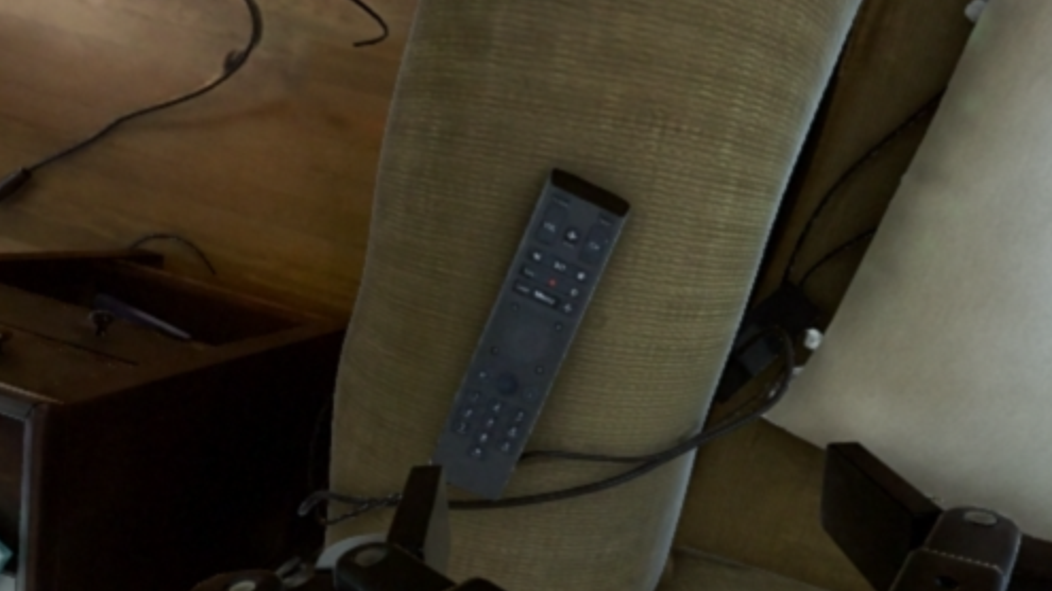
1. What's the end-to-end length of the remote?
~178 millimeters.
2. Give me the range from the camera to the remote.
~364 millimeters.
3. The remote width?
~45 millimeters.
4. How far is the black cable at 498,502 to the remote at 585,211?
~177 millimeters.
